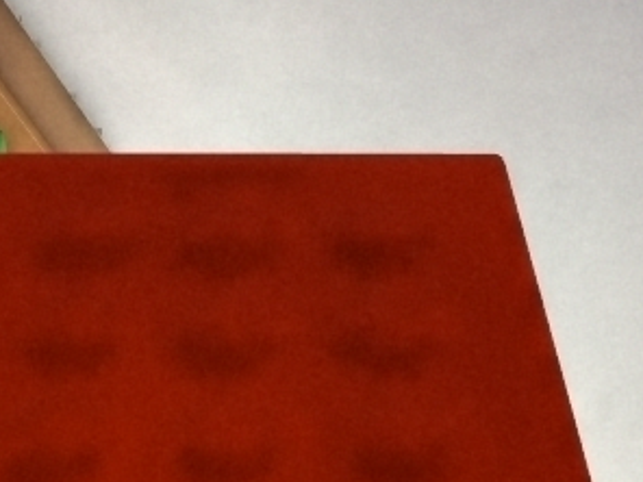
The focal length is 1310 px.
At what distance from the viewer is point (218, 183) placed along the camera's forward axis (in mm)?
125

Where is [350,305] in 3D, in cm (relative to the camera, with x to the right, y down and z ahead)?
(0.2, 0.5, 11.1)

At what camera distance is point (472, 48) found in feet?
1.340

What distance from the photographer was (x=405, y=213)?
122mm

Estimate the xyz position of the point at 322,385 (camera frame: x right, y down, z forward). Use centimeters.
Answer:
(0.0, 1.1, 10.3)

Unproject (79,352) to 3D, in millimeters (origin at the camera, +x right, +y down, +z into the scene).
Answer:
(-20, 9, 105)

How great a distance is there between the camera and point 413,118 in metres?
0.423

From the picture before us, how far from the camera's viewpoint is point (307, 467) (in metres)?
0.096

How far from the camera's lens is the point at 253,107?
41.9cm

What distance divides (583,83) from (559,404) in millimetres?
327

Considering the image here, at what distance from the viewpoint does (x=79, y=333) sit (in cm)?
10.6

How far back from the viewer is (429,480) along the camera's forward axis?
9.5cm

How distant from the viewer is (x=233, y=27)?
1.316 feet
